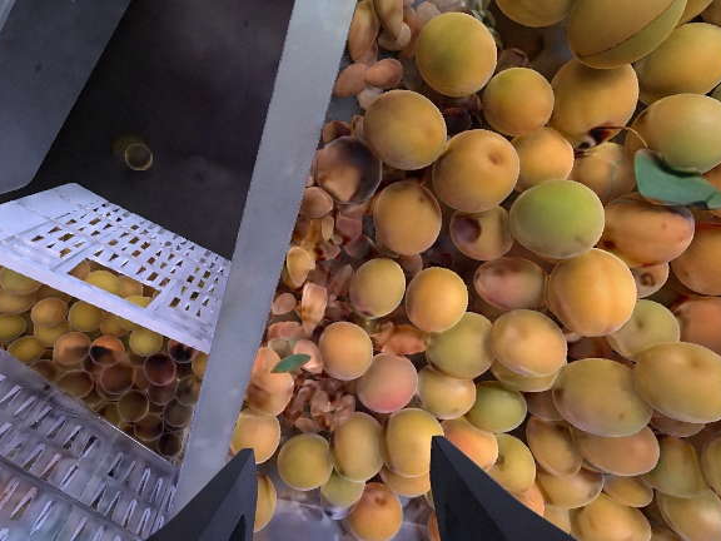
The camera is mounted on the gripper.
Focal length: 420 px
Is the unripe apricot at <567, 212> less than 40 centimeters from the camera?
Yes
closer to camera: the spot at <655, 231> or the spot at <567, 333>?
The spot at <655, 231>
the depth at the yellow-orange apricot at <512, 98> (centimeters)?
21.6 centimeters
